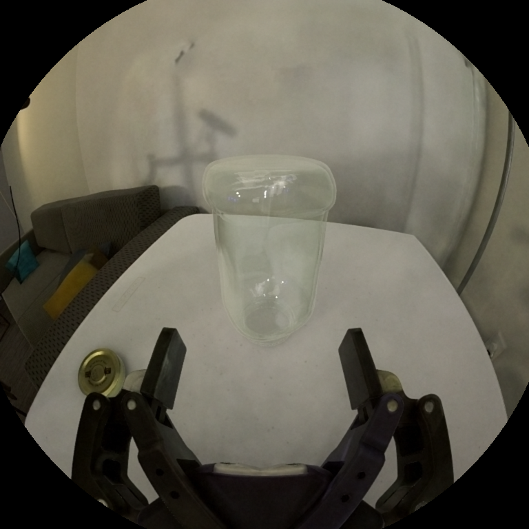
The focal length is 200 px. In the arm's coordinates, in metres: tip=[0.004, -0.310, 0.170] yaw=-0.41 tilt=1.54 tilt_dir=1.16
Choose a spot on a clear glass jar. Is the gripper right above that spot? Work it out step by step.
Clear glass jar: pixel (258, 236)
Going straight down, the gripper lands at: (263, 381)
Offset right in the picture ≈ -0.001 m
Offset up in the picture ≈ 0.026 m
Picture right, in the arm's axes = (cos(yaw), sin(yaw)) = (cos(-0.41), sin(-0.41)) = (0.917, -0.399)
Picture up, in the arm's axes = (-sin(yaw), cos(yaw)) = (0.399, 0.917)
Move = offset right × picture right + offset up × picture up = -0.001 × (0.917, -0.399) + 0.026 × (0.399, 0.917) = (0.009, 0.024) m
New position = tip + move = (0.004, -0.310) + (0.009, 0.024) = (0.013, -0.286) m
Distance to move = √(0.009² + 0.024²) = 0.026 m
Lined up (within 0.02 m)? 0.026 ≥ 0.02, so no
